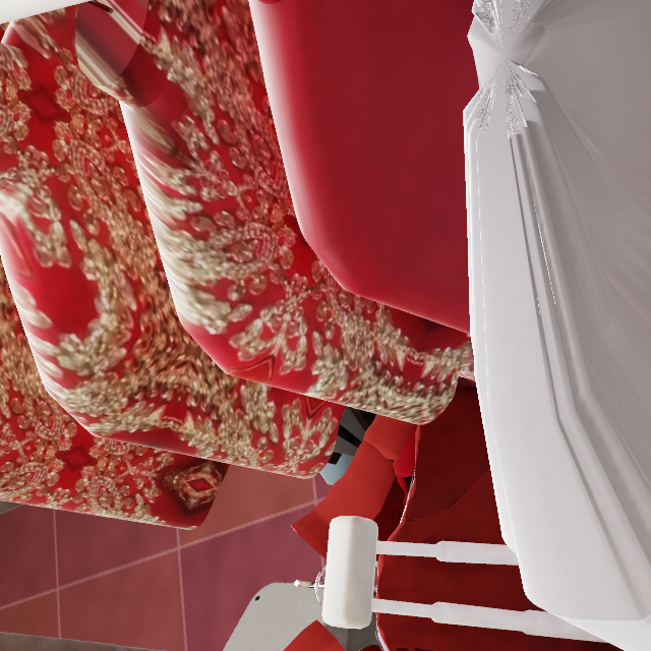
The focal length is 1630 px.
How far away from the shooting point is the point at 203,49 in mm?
1108

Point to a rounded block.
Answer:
[351, 609]

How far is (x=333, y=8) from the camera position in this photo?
1.04 metres

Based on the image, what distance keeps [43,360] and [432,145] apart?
13.25 inches

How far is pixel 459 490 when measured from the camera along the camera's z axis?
5.024 feet

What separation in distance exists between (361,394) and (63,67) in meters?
0.33

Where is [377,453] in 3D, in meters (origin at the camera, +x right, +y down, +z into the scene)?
(0.050, 0.122, 1.558)

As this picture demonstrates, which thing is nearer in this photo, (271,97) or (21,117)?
(271,97)

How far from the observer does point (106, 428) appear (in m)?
1.21

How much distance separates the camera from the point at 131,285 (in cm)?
121.2

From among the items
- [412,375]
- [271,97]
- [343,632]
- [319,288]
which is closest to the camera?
[271,97]

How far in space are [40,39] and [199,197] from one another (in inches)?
8.57

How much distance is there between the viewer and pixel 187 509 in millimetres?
1482

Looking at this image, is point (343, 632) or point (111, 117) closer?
point (111, 117)

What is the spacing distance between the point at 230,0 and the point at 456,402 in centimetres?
56.9

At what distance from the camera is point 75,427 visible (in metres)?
1.36

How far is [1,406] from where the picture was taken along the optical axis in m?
1.30

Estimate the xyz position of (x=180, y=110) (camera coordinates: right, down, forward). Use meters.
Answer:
(-0.098, -0.146, 1.100)
